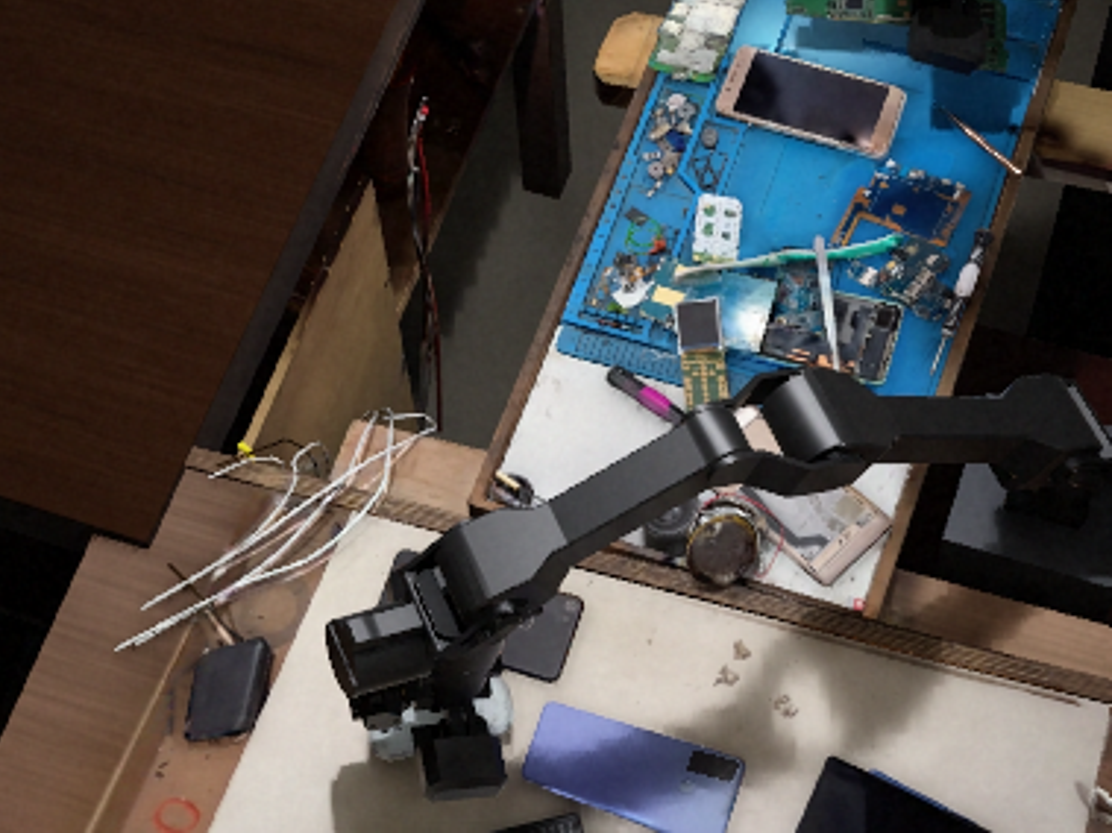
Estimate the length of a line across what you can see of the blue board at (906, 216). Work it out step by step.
Physical span ≈ 9.0 cm
Edges: (853, 197), (953, 233)
Span in the image = √((953 - 853)² + (233 - 197)²) = 106 px
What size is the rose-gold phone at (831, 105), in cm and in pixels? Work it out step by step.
Physical span ≈ 15.1 cm
Edges: (727, 78), (894, 122)
Span in the image = √((894 - 727)² + (122 - 78)²) = 173 px
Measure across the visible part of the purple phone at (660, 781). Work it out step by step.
Physical span ≈ 16.4 cm
Edges: (531, 739), (733, 806)
Span in the image = √((733 - 531)² + (806 - 739)²) = 213 px
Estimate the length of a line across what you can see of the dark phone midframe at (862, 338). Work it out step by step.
Physical span ≈ 4.8 cm
Edges: (836, 334), (894, 345)
Span in the image = √((894 - 836)² + (345 - 334)²) = 59 px
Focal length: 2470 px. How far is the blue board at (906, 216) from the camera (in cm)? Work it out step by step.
Distance = focal length × physical span / span in the image = 2470 × 9.0 / 106 = 209.7 cm
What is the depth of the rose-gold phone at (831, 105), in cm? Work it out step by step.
Distance = focal length × physical span / span in the image = 2470 × 15.1 / 173 = 215.6 cm
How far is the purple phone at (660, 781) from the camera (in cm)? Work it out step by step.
Distance = focal length × physical span / span in the image = 2470 × 16.4 / 213 = 190.2 cm
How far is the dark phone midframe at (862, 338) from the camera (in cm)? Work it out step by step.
Distance = focal length × physical span / span in the image = 2470 × 4.8 / 59 = 200.9 cm
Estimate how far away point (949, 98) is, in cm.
217.7
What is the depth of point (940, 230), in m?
2.110
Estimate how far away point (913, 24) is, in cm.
205.5
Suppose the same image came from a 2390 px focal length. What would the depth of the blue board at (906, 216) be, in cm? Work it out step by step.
Distance = focal length × physical span / span in the image = 2390 × 9.0 / 106 = 202.9 cm
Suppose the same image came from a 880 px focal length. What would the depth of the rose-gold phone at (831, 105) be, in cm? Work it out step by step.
Distance = focal length × physical span / span in the image = 880 × 15.1 / 173 = 76.8 cm
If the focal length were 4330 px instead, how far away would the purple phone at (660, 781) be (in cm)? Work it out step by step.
Distance = focal length × physical span / span in the image = 4330 × 16.4 / 213 = 333.4 cm
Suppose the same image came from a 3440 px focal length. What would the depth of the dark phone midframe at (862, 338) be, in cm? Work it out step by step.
Distance = focal length × physical span / span in the image = 3440 × 4.8 / 59 = 279.9 cm
